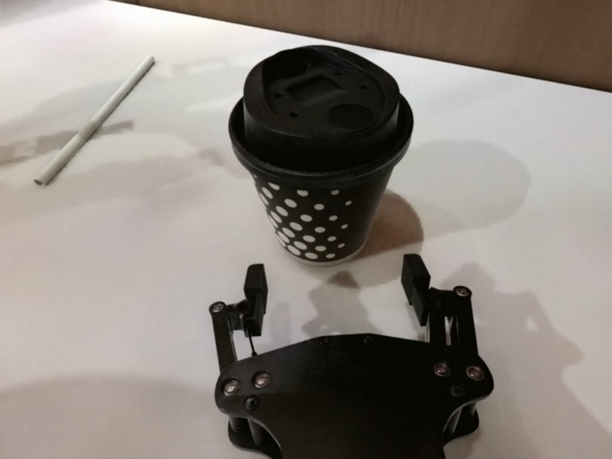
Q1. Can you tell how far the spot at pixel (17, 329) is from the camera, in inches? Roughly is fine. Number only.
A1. 8

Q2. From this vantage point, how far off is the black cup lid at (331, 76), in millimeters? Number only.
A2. 164

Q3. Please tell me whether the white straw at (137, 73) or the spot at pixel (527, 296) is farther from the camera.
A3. white straw at (137, 73)

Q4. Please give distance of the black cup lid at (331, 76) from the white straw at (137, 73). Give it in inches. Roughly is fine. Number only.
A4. 12

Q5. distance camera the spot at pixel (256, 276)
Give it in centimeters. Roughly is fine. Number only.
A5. 16

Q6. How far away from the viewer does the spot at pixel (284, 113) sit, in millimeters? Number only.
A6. 146

